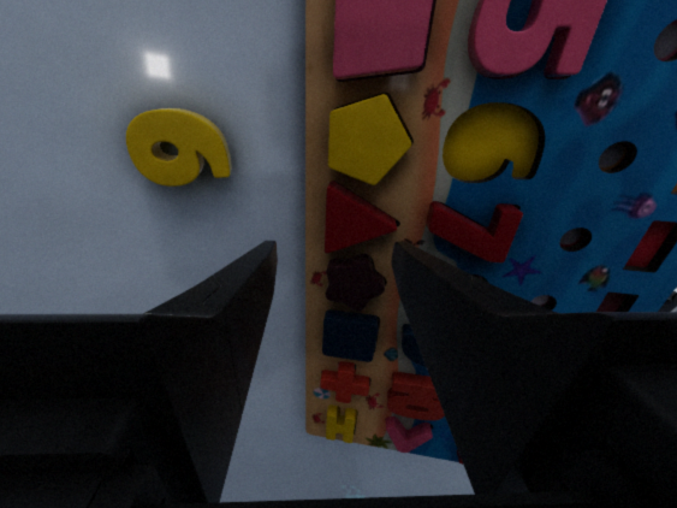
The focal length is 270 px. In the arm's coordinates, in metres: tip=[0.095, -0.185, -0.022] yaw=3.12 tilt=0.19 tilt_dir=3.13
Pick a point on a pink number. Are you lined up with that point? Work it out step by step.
Pink number: at (493, 43)
Going straight down, the gripper lands at: (318, 220)
Gap right in the image ≈ 0.052 m
Gap up in the image ≈ 0.073 m
Image right, in the arm's axes = (cos(yaw), sin(yaw)) = (cos(3.12), sin(3.12)) = (-1.000, 0.022)
Image up, in the arm's axes = (-sin(yaw), cos(yaw)) = (-0.022, -1.000)
Move = gap right × image right + gap up × image up = 0.052 × (-1.000, 0.022) + 0.073 × (-0.022, -1.000) = (-0.054, -0.072) m
New position = tip + move = (0.095, -0.185) + (-0.054, -0.072) = (0.041, -0.257) m
Distance to move = √((-0.054)² + (-0.072)²) = 0.090 m
Lined up (within 0.02 m)? 0.090 ≥ 0.02, so no
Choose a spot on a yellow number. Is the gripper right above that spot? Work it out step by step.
Yellow number: at (149, 128)
Going straight down, the gripper lands at: (318, 220)
Gap right in the image ≈ -0.067 m
Gap up in the image ≈ 0.043 m
Image right, in the arm's axes = (cos(yaw), sin(yaw)) = (cos(3.12), sin(3.12)) = (-1.000, 0.022)
Image up, in the arm's axes = (-sin(yaw), cos(yaw)) = (-0.022, -1.000)
Move = gap right × image right + gap up × image up = -0.067 × (-1.000, 0.022) + 0.043 × (-0.022, -1.000) = (0.066, -0.044) m
New position = tip + move = (0.095, -0.185) + (0.066, -0.044) = (0.161, -0.229) m
Distance to move = √(0.066² + (-0.044)²) = 0.079 m
Lined up (within 0.02 m)? 0.079 ≥ 0.02, so no
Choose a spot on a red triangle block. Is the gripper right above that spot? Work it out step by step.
Red triangle block: at (346, 228)
Going straight down, the gripper lands at: (318, 220)
Gap right in the image ≈ 0.012 m
Gap up in the image ≈ 0.000 m
Image right, in the arm's axes = (cos(yaw), sin(yaw)) = (cos(3.12), sin(3.12)) = (-1.000, 0.022)
Image up, in the arm's axes = (-sin(yaw), cos(yaw)) = (-0.022, -1.000)
Move = gap right × image right + gap up × image up = 0.012 × (-1.000, 0.022) + 0.000 × (-0.022, -1.000) = (-0.012, 0.000) m
New position = tip + move = (0.095, -0.185) + (-0.012, 0.000) = (0.083, -0.185) m
Distance to move = √((-0.012)² + 0.000²) = 0.012 m
Lined up (within 0.02 m)? 0.012 < 0.02, so yes
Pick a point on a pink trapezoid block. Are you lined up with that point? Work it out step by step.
Pink trapezoid block: at (378, 19)
Going straight down, the gripper lands at: (318, 220)
Gap right in the image ≈ 0.016 m
Gap up in the image ≈ 0.080 m
Image right, in the arm's axes = (cos(yaw), sin(yaw)) = (cos(3.12), sin(3.12)) = (-1.000, 0.022)
Image up, in the arm's axes = (-sin(yaw), cos(yaw)) = (-0.022, -1.000)
Move = gap right × image right + gap up × image up = 0.016 × (-1.000, 0.022) + 0.080 × (-0.022, -1.000) = (-0.018, -0.080) m
New position = tip + move = (0.095, -0.185) + (-0.018, -0.080) = (0.077, -0.265) m
Distance to move = √((-0.018)² + (-0.080)²) = 0.082 m
Lined up (within 0.02 m)? 0.082 ≥ 0.02, so no
